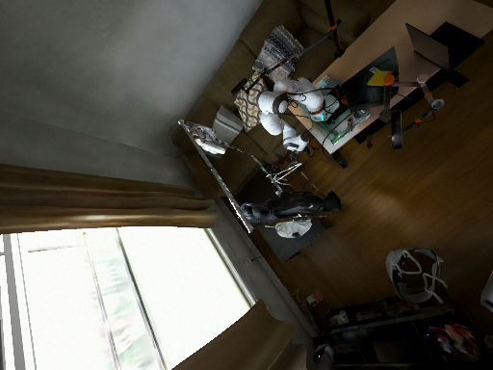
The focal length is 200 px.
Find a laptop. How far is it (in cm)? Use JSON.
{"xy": [434, 45], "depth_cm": 108.6}
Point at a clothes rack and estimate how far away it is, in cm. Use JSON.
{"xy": [252, 223], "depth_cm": 90.6}
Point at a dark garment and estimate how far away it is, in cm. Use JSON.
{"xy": [310, 204], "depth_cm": 95.0}
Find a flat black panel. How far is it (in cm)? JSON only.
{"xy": [357, 86], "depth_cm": 141.1}
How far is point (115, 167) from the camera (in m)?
2.053
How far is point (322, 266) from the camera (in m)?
2.217
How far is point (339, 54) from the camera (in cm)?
164.9
